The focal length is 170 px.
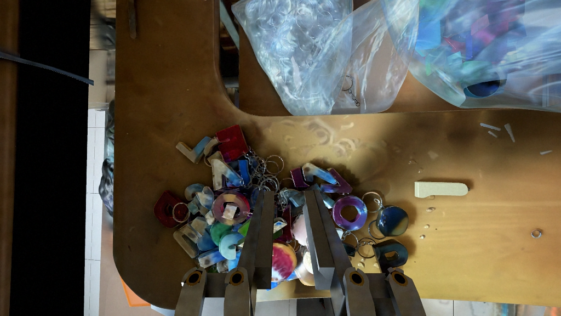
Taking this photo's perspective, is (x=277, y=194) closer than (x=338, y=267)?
No

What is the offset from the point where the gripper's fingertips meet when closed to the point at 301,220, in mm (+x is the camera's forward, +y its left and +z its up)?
(68, -19, -41)

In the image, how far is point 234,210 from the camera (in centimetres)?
19.9

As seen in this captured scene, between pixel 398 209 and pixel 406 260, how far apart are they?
61 millimetres

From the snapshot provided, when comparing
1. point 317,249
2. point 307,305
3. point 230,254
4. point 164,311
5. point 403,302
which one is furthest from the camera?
point 307,305

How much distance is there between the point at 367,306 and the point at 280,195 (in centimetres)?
15.7

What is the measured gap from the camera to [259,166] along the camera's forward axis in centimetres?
22.8

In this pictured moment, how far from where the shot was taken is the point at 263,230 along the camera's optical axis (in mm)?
104

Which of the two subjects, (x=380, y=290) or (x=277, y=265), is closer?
(x=380, y=290)

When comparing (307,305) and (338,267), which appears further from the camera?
(307,305)

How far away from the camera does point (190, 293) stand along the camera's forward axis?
0.069 m

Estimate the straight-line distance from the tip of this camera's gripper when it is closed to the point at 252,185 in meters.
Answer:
0.078

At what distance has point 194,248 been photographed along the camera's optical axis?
22.4cm

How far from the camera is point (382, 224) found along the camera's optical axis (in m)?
0.211

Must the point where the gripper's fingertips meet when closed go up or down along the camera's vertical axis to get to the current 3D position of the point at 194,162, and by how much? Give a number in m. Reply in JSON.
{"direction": "up", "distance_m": 0.030}

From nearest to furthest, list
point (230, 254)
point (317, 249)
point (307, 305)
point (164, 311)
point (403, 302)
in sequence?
point (403, 302) → point (317, 249) → point (230, 254) → point (164, 311) → point (307, 305)

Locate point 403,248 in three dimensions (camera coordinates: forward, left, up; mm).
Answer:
(208, -148, -109)

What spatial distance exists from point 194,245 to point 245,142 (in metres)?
0.150

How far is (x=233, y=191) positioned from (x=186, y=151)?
0.095 m

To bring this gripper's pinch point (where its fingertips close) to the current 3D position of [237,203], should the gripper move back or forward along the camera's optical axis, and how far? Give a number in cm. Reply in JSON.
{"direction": "forward", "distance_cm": 5.7}

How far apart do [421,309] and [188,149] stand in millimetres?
258

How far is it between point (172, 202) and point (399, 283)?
0.848 feet

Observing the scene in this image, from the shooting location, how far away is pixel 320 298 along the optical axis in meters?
0.864

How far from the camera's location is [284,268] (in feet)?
0.700

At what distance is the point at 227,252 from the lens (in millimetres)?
203

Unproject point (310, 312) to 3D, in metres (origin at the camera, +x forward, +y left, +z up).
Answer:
(0.879, -0.154, -0.784)

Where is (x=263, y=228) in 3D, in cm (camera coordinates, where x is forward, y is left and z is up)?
(10.5, 1.0, -4.3)
